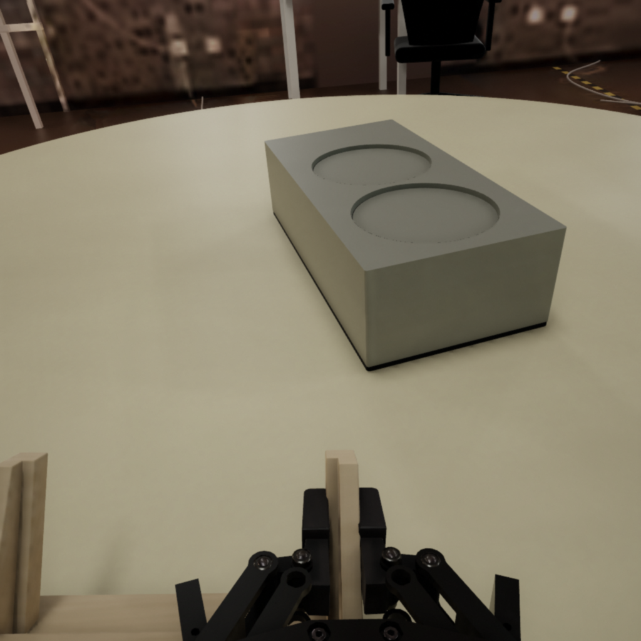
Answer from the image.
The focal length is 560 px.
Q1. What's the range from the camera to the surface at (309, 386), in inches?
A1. 12.3 inches

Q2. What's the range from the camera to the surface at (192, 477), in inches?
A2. 10.4 inches

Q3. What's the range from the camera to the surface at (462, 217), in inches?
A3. 13.1 inches

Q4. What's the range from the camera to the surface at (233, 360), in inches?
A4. 13.3 inches

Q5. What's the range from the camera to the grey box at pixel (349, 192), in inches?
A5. 14.6 inches

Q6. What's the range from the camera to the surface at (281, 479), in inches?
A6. 10.2 inches

